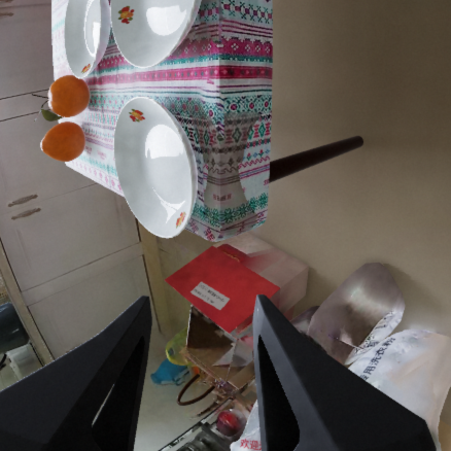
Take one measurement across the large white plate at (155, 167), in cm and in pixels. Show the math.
True size: about 17.5 cm
Edge pixels: (138, 97), (173, 236)
Size in the image = sqrt((173 - 138)^2 + (236 - 97)^2) = 143 px
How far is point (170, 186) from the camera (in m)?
0.394
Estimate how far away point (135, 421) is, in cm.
8.3
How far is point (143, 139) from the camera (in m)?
0.412
